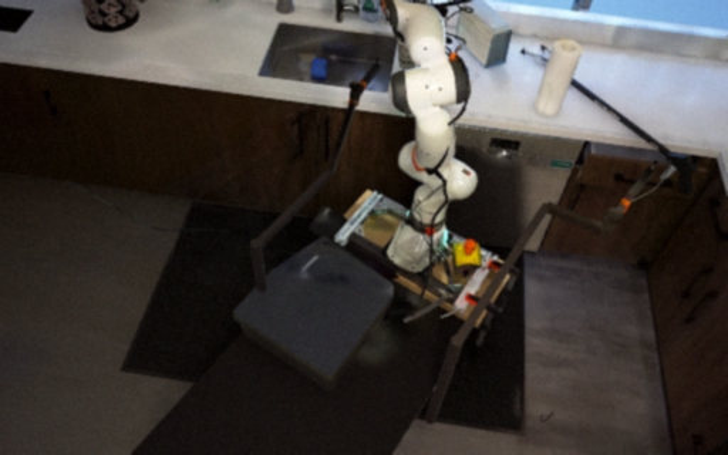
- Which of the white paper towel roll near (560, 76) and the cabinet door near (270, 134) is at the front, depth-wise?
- When the white paper towel roll near (560, 76) and the cabinet door near (270, 134) are compared by distance to the camera, the closer is the white paper towel roll.
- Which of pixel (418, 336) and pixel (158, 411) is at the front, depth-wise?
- When pixel (418, 336) and pixel (158, 411) are compared by distance to the camera, the closer is pixel (418, 336).
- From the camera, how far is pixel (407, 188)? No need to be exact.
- The camera's distance to pixel (407, 188) comes out to 2.8 m.
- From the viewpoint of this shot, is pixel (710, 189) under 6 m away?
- yep
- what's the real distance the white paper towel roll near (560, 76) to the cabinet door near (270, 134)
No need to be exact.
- The 3D distance between the white paper towel roll near (560, 76) and the cabinet door near (270, 134) comes to 1.2 m.
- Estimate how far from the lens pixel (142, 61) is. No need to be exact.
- The depth at pixel (142, 61) is 2.6 m.
